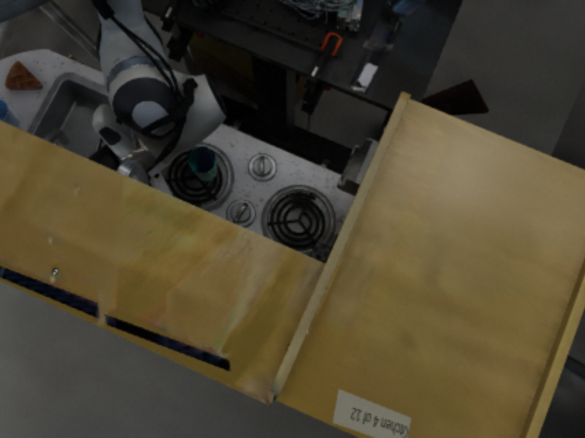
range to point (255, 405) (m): 1.73
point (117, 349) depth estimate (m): 1.75
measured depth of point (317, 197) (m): 1.25
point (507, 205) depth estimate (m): 0.81
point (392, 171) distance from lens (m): 0.82
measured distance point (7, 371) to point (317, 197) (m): 1.00
